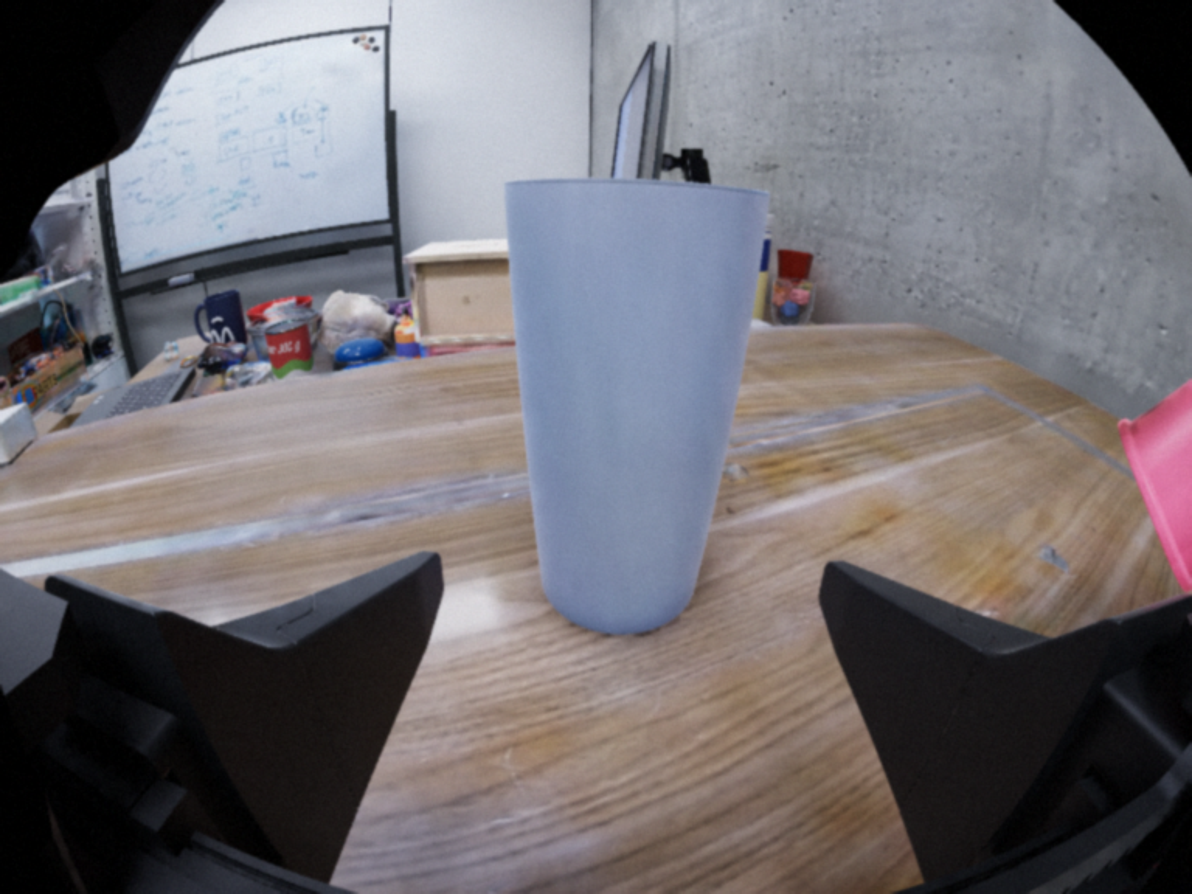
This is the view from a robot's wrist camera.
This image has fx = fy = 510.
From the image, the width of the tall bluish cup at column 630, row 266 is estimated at 7 cm.
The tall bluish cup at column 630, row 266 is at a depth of 13 cm.
